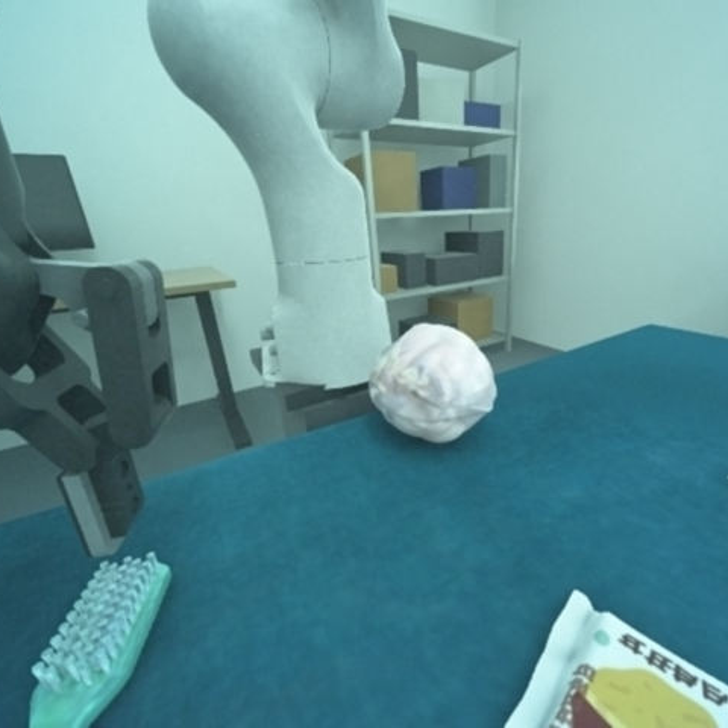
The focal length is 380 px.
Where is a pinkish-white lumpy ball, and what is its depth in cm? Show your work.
Location: (426, 401)
Endpoints: (386, 418), (479, 348)
Apparent size = √((479 − 386)² + (418 − 348)²) = 116 px
Physical size ≈ 9.9 cm
Distance = focal length × physical size / apparent size = 380 × 9.9 / 116 = 32.4 cm
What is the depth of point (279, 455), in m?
0.341
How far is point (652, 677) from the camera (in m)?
0.145
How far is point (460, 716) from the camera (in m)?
0.157
